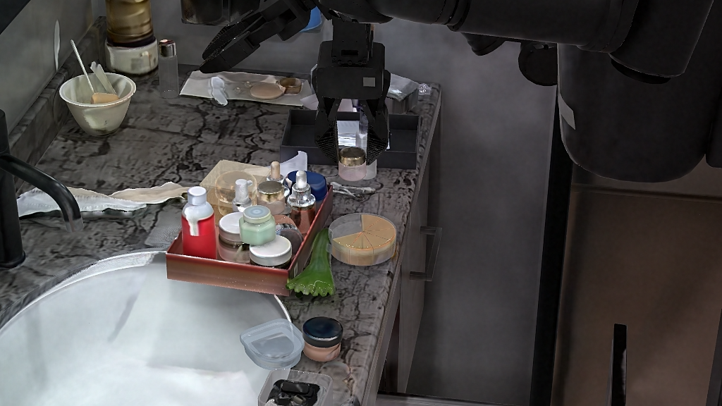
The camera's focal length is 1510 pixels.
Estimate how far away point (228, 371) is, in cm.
191.8
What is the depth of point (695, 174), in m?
3.697
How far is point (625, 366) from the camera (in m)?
2.001
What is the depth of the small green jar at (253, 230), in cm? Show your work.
Actual size ~ 4.4 cm
Edge pixels: (239, 232), (275, 229)
Size in the image = sqrt((275 - 239)**2 + (232 - 229)**2) = 36 px
Depth = focal length * actual size / size in the image = 1510 * 4.4 / 36 = 184.6 cm
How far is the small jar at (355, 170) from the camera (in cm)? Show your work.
Actual size ~ 3.6 cm
Edge pixels: (338, 170), (366, 170)
Size in the image = 366 - 338 = 28 px
Depth = focal length * actual size / size in the image = 1510 * 3.6 / 28 = 194.1 cm
